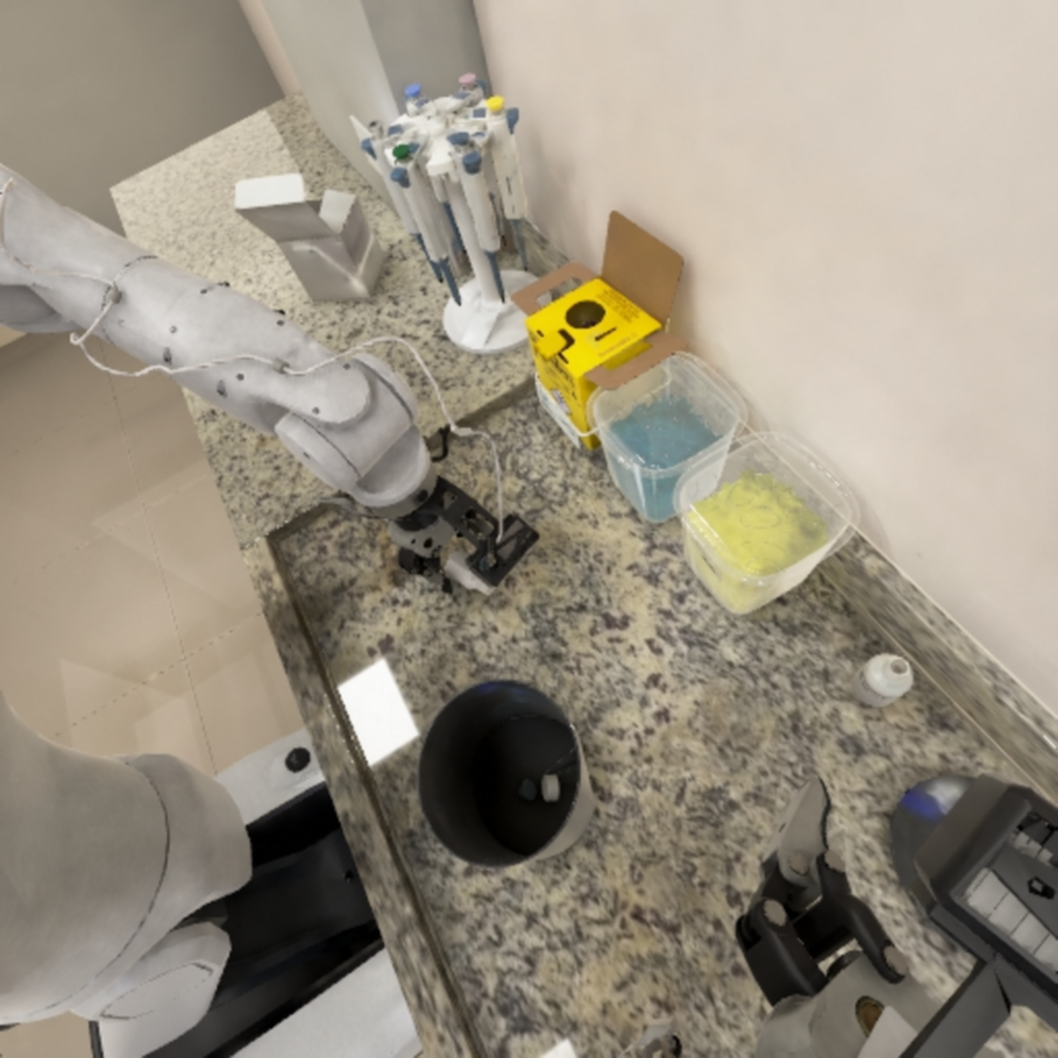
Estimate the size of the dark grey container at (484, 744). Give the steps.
True size ≈ 13.5 cm
Opposite edges: (417, 791), (582, 754)
Size in pixels = √((582 - 417)² + (791 - 754)²) = 169 px
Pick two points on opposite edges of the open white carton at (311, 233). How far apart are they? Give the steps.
True size ≈ 14.4 cm
Opposite edges: (285, 256), (357, 194)
Size in pixels = √((357 - 285)² + (256 - 194)²) = 95 px
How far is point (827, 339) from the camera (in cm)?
49.5
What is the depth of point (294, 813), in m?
1.169
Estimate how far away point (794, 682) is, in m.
0.615
